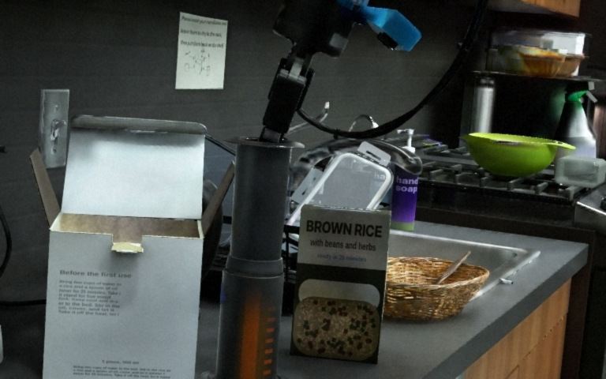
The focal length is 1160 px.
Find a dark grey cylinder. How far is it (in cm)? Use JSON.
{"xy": [262, 163], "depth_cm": 114.8}
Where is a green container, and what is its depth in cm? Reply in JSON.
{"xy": [495, 152], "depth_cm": 247.0}
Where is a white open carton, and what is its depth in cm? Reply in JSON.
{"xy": [121, 325], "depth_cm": 118.8}
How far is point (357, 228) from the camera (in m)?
1.321
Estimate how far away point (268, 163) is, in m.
1.149
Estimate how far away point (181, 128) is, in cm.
133.2
